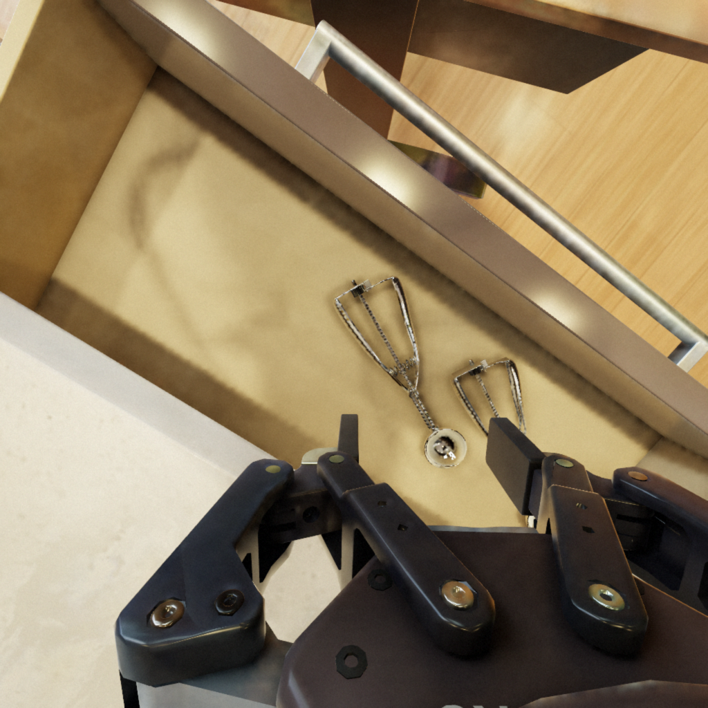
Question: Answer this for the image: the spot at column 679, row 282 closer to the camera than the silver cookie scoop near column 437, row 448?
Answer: no

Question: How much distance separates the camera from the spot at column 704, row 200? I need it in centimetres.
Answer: 102.0 cm

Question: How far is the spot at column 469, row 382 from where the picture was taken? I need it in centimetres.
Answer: 38.4 cm

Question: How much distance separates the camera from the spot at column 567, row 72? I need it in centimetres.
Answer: 39.6 cm

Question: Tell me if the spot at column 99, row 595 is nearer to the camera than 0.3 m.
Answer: yes

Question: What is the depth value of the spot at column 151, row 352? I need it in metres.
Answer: 0.375 m

